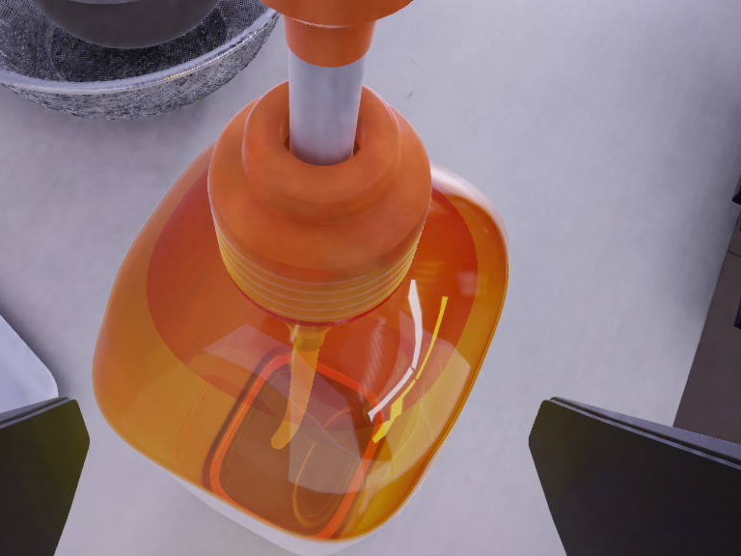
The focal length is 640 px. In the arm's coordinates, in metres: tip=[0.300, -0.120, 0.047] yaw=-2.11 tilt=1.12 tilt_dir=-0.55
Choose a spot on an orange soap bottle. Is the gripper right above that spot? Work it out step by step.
Orange soap bottle: at (274, 378)
Where the gripper would land: (307, 428)
Error right in the picture ≈ -0.007 m
Error up in the picture ≈ 0.008 m
Picture right, in the arm's axes = (cos(yaw), sin(yaw)) = (cos(-2.11), sin(-2.11)) = (-0.513, -0.858)
Picture up, in the arm's axes = (-sin(yaw), cos(yaw)) = (0.858, -0.513)
Move = error right · picture right + error up · picture up = -0.007 · (-0.513, -0.858) + 0.008 · (0.858, -0.513) = (0.010, 0.002) m
Goal = tip + move = (0.300, -0.120) + (0.010, 0.002) = (0.310, -0.118) m
Length of the move = √(0.010² + 0.002²) = 0.010 m
Lined up (within 0.02 m)? 0.010 < 0.02, so yes
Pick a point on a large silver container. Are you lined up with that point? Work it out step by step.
Large silver container: at (158, 102)
Where the gripper would land: (307, 428)
Error right in the picture ≈ -0.072 m
Error up in the picture ≈ 0.199 m
Picture right, in the arm's axes = (cos(yaw), sin(yaw)) = (cos(-2.11), sin(-2.11)) = (-0.513, -0.858)
Picture up, in the arm's axes = (-sin(yaw), cos(yaw)) = (0.858, -0.513)
Move = error right · picture right + error up · picture up = -0.072 · (-0.513, -0.858) + 0.199 · (0.858, -0.513) = (0.208, -0.040) m
Goal = tip + move = (0.300, -0.120) + (0.208, -0.040) = (0.508, -0.160) m
Length of the move = √(0.208² + (-0.040)²) = 0.212 m
Lined up (within 0.02 m)? 0.212 ≥ 0.02, so no
